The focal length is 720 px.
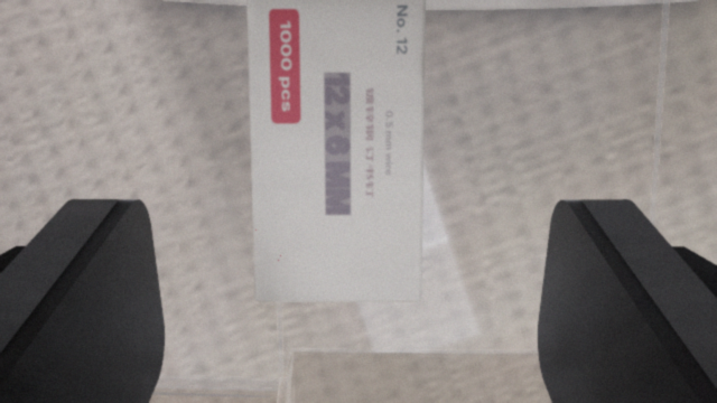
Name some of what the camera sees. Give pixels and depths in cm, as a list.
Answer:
- small white box [326, 226]: 12.7 cm

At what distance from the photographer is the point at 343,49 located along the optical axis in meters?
0.121

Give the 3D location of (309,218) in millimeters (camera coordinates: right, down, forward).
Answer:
(-9, 3, 126)

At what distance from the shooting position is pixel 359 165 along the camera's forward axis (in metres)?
0.125

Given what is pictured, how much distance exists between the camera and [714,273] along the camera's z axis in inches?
2.64

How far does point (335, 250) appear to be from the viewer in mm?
127

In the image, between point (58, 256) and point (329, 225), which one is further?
point (329, 225)

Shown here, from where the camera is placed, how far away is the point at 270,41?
0.121 metres

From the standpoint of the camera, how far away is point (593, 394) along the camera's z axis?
0.212 ft

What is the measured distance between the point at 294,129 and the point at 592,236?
0.225 feet

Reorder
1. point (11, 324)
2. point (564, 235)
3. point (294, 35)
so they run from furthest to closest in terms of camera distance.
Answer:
point (294, 35), point (564, 235), point (11, 324)

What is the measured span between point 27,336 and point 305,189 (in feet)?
0.252

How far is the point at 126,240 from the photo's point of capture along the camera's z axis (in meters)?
0.070

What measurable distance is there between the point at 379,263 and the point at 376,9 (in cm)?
4.4

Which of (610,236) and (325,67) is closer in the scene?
(610,236)

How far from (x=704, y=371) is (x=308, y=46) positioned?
0.290 ft

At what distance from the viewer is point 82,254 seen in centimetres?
6.2

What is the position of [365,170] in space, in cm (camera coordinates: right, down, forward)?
(0.1, -0.5, 12.5)
